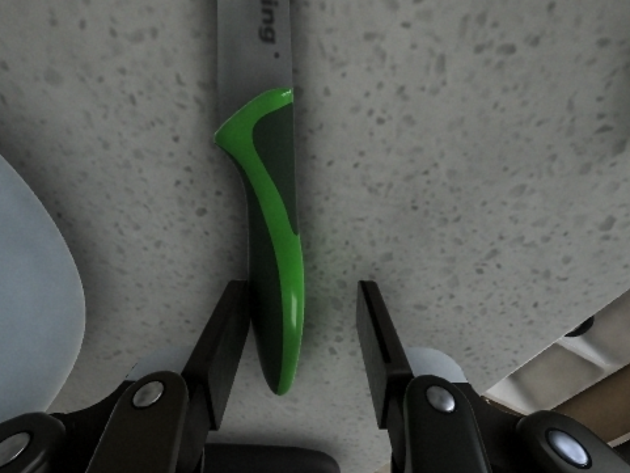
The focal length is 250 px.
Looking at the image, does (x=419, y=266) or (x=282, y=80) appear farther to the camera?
(x=419, y=266)

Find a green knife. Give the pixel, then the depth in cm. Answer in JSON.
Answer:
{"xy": [254, 134], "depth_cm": 6.8}

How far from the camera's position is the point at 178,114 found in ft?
0.25

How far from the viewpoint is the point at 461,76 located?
70 millimetres

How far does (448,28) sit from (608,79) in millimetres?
46

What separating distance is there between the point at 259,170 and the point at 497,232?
8.3 centimetres

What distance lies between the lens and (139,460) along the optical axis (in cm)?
3.8

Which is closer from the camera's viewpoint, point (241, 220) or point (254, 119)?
point (254, 119)

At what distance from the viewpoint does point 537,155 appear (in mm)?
77

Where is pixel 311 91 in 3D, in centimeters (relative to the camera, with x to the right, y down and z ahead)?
(-0.1, -4.3, 7.3)

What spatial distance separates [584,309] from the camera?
10.1cm

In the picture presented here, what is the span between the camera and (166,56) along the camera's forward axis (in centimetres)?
7.1

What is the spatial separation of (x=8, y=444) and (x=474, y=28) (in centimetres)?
12.8

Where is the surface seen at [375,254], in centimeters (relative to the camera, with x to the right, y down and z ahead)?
(2.2, 0.7, 9.5)

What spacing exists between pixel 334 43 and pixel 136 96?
2.41 inches

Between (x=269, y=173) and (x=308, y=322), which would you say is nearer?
(x=269, y=173)

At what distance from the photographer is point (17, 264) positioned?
0.07 metres

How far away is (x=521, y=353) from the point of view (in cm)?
11.2
